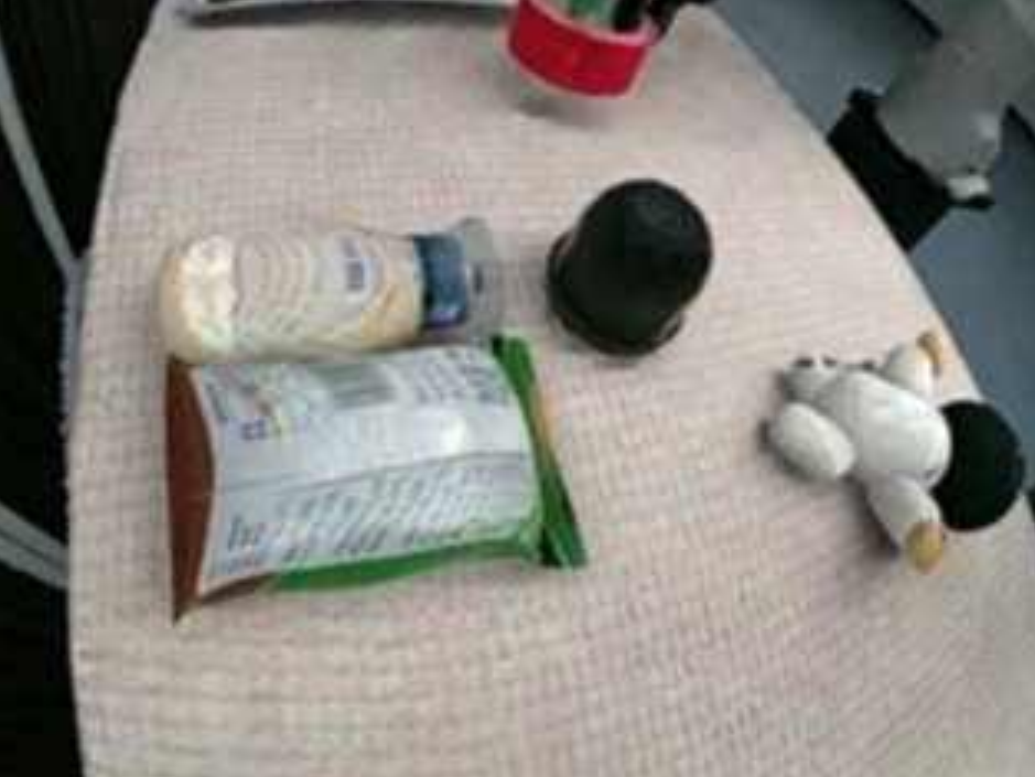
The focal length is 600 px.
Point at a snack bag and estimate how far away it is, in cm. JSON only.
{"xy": [332, 461], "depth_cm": 18.3}
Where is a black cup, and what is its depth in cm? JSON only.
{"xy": [649, 286], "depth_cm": 26.4}
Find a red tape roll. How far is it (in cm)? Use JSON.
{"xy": [560, 31], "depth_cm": 35.2}
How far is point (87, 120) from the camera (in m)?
0.790
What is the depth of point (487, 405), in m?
0.209
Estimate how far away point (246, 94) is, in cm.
36.4
